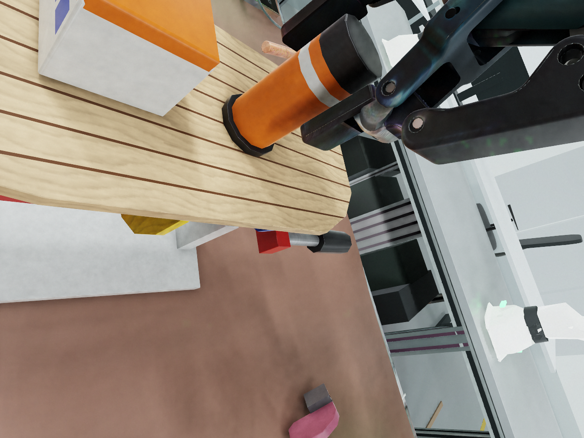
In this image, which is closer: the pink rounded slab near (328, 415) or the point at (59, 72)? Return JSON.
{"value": "point at (59, 72)"}

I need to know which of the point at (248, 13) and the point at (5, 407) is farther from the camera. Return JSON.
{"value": "point at (248, 13)"}

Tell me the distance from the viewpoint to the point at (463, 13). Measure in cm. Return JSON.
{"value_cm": 11.0}

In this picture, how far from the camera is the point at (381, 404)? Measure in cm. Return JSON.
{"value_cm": 57.3}

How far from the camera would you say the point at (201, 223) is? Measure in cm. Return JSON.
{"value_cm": 33.5}

